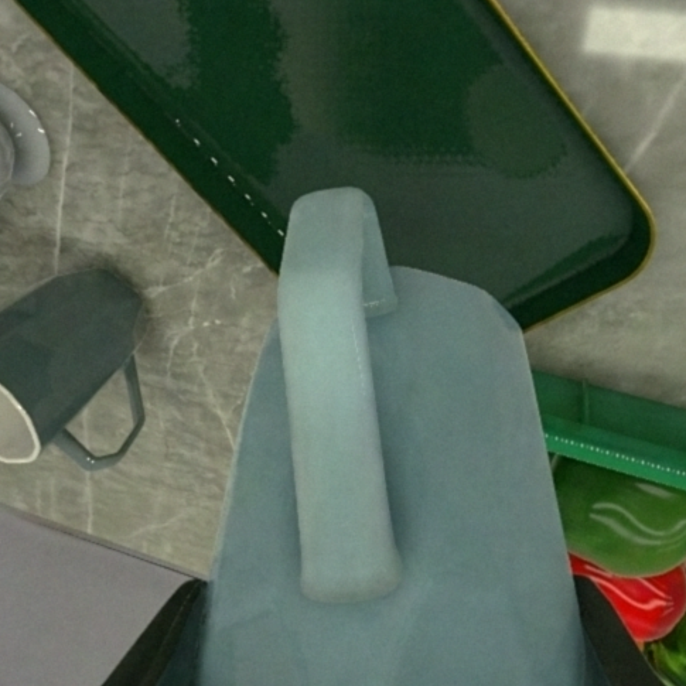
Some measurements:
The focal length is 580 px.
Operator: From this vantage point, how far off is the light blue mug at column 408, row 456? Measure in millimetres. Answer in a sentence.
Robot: The distance between the lens and the light blue mug at column 408, row 456 is 114 mm.
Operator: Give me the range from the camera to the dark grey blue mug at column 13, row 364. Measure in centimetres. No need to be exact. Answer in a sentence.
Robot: The depth of the dark grey blue mug at column 13, row 364 is 34 cm.
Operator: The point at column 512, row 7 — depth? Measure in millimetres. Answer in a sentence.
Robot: Relative to the camera, the point at column 512, row 7 sits at a depth of 225 mm.
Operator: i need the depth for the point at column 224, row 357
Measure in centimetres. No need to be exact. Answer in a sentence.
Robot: The depth of the point at column 224, row 357 is 43 cm.
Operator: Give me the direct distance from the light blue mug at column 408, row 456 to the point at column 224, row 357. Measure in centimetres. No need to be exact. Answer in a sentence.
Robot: Measured in 3D, the distance from the light blue mug at column 408, row 456 to the point at column 224, row 357 is 33 cm.
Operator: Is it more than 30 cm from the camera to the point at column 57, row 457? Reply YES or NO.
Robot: YES
